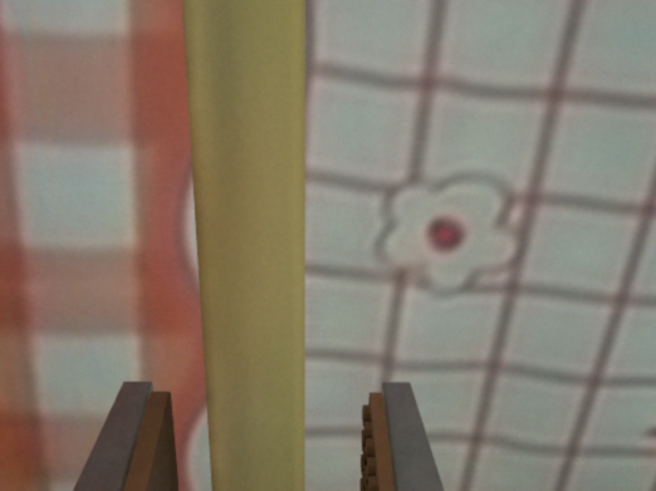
**what depth is pixel 285,374 at
Report lengths in cm. Tell me briefly.**
Estimated at 11.2 cm.

**Pixel 243,112 nearer to the lens than pixel 407,481?**
yes

**Compute the depth of pixel 233,201 in camera coordinates. Report lengths in cm. Tell me briefly.**
Around 10.1 cm.

**What's the depth of pixel 259,384 in this frame in cm? Tell me briefly.**
11.3 cm or so.

